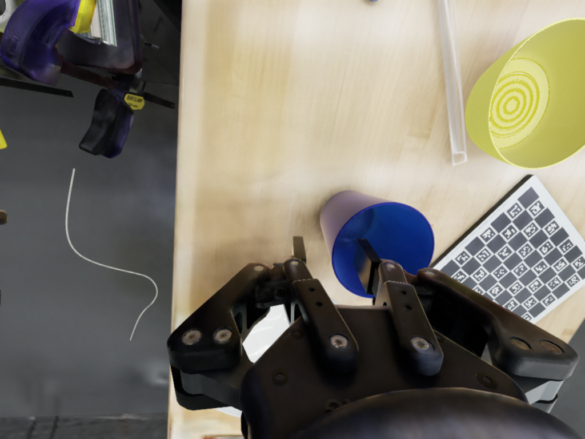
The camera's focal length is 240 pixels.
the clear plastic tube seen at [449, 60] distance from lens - 23 centimetres
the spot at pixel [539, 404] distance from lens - 8 centimetres
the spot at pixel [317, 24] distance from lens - 22 centimetres
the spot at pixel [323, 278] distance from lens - 30 centimetres
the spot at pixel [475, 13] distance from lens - 22 centimetres
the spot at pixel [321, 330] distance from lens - 8 centimetres
